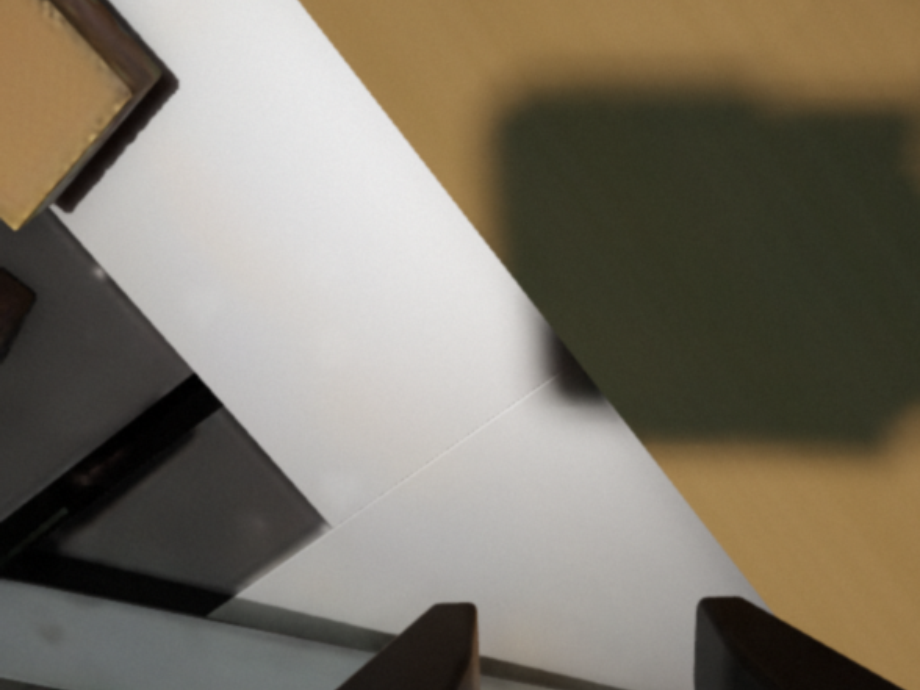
| end effector to the spot at (202,470) axial | 15.9 centimetres |
| distance camera to the spot at (617,420) | 24.2 centimetres |
| TCP approach distance the spot at (172,482) | 16.1 centimetres |
